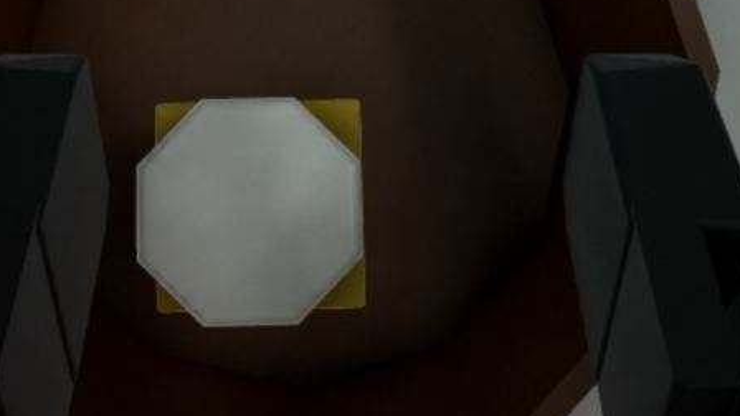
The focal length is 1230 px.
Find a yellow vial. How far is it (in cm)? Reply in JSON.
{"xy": [258, 205], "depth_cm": 10.3}
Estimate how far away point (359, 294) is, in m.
0.118
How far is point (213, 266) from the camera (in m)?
0.102
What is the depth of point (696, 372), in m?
0.070
